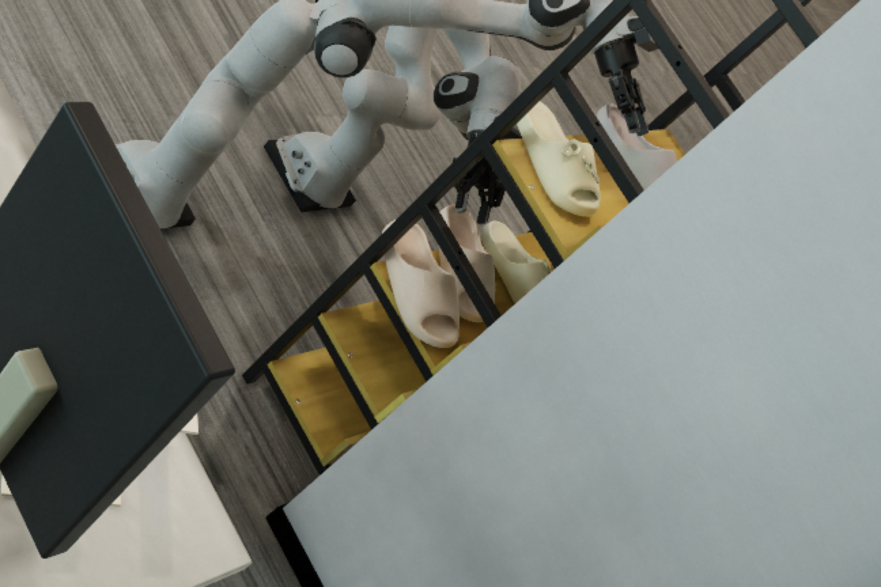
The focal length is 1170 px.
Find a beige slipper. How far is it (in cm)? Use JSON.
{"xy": [437, 299], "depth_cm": 215.1}
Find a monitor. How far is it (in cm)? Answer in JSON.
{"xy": [68, 300], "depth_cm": 88.5}
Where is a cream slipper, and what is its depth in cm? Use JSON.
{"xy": [558, 163], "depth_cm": 198.7}
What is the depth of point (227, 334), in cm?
251.0
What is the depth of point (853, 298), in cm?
152.1
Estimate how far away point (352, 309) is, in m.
2.36
